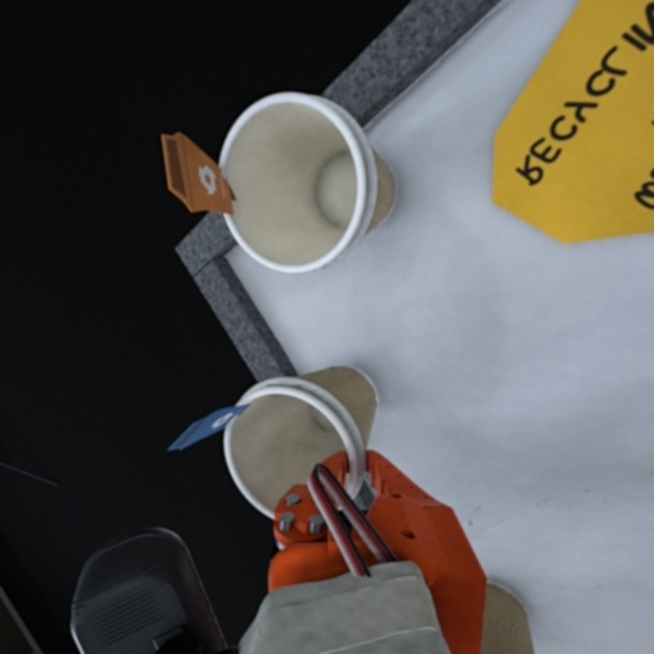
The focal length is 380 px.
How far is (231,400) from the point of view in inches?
56.23

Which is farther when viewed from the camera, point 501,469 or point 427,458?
point 427,458

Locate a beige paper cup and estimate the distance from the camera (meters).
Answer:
(362, 393), 0.249 meters

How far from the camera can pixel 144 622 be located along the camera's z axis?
0.10 meters

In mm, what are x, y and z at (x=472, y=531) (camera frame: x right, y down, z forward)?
(117, 164, 307)

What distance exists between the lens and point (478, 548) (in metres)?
0.31

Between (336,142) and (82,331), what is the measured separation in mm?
1874

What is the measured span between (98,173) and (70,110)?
234mm

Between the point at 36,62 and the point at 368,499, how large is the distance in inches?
74.13

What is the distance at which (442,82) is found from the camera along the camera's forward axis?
231 mm

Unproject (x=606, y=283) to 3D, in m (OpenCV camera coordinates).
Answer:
(0.162, -0.025, 0.222)

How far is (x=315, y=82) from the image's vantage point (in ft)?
3.19

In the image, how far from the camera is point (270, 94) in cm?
103.3

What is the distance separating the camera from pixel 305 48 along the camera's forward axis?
959 mm

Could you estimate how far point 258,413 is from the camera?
0.788 ft

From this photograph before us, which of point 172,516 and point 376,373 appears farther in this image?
point 172,516

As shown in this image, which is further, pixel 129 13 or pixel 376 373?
pixel 129 13

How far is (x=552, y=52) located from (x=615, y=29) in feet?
0.09
